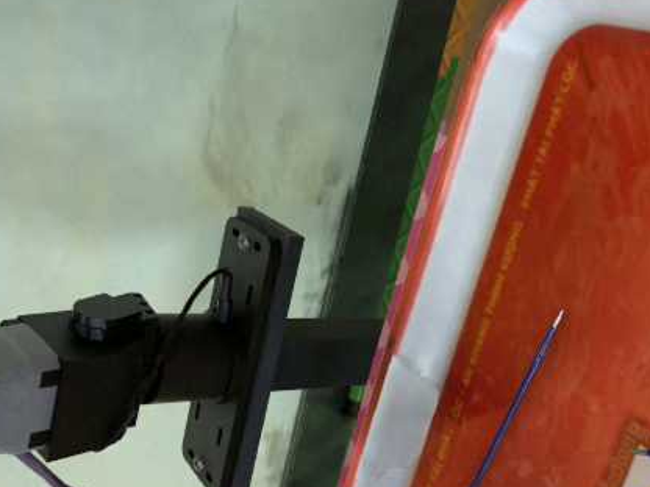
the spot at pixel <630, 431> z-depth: 29.7 centimeters
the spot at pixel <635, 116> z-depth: 30.3 centimeters
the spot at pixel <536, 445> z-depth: 33.5 centimeters
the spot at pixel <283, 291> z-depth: 51.5 centimeters
